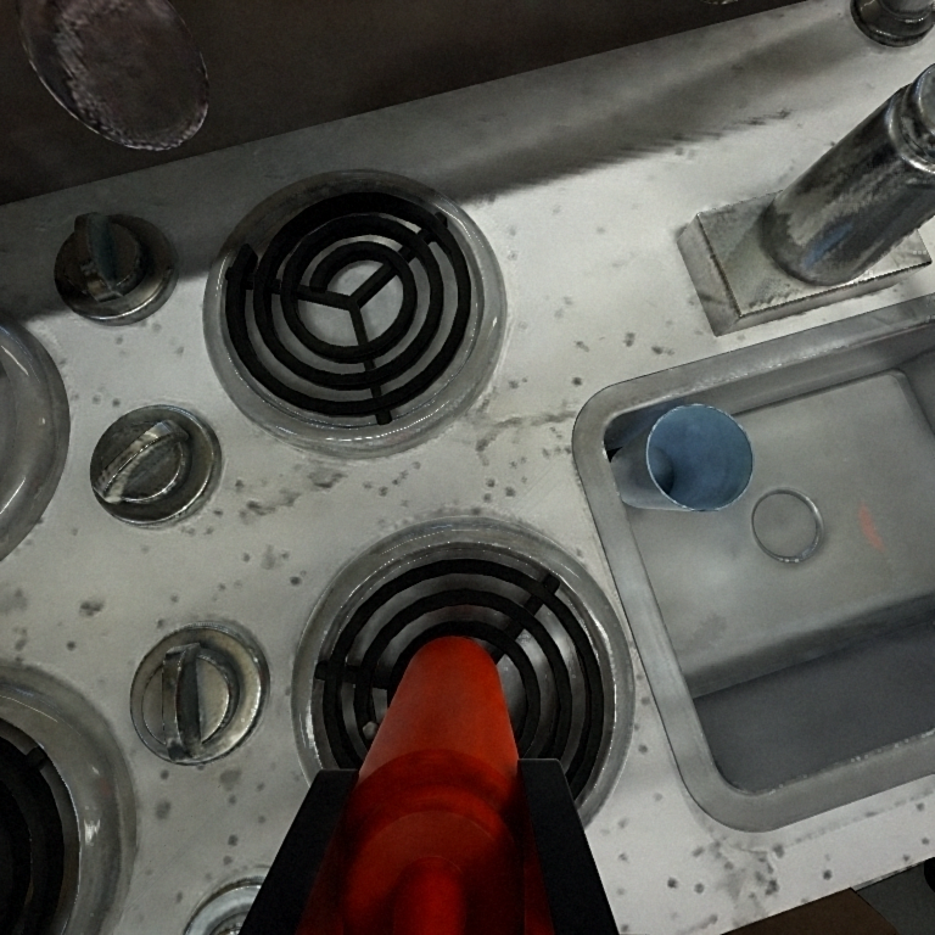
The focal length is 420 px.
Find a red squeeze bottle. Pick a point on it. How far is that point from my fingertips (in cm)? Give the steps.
Where the fingertips would meet: pixel (438, 821), depth ~ 7.6 cm
Red squeeze bottle: pixel (438, 804), depth ~ 6.3 cm
Ahead = object depth - fingertip depth = 6.3 - 7.6 = -1.3 cm
Right of the fingertips ~ 0.1 cm
Down from the fingertips ~ -1.4 cm
Distance = sqrt(ahead**2 + right**2 + down**2) = sqrt((-1.3)**2 + 0.1**2 + (-1.4)**2) = 1.9 cm
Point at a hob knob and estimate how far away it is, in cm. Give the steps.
Pixel: (100, 250)
Opposite edges: (69, 240), (140, 281)
Apparent span = sqrt((140 - 69)**2 + (281 - 240)**2) = 82 px
Actual span ~ 3.4 cm
Distance = focal length * actual span / apparent span = 420 * 3.4 / 82 = 17.4 cm
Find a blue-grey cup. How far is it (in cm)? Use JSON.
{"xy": [701, 471], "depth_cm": 22.1}
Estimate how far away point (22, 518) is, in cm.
17.2
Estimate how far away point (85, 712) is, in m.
0.165
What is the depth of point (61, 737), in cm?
15.6
